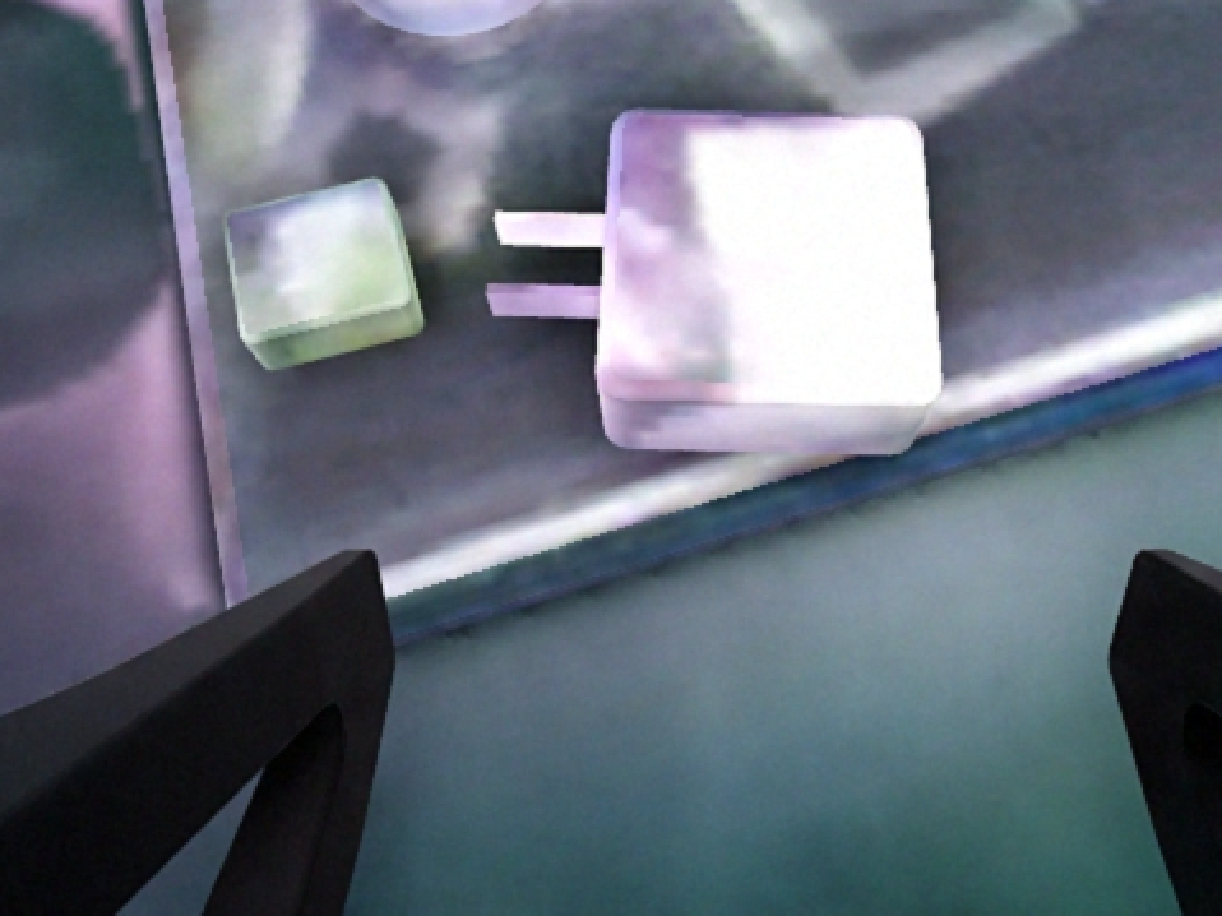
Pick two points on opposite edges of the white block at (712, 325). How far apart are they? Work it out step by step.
Physical size ≈ 4.9 cm
Opposite edges: (710, 451), (718, 110)
Size in the image = √((718 - 710)² + (451 - 110)²) = 341 px
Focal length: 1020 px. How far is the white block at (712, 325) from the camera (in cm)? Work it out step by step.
Distance = focal length × physical size / size in the image = 1020 × 4.9 / 341 = 14.7 cm
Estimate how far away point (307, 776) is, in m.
0.084
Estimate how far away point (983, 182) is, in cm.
16.6
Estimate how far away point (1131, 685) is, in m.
0.096
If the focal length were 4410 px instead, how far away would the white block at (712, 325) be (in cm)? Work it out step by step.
Distance = focal length × physical size / size in the image = 4410 × 4.9 / 341 = 63.4 cm
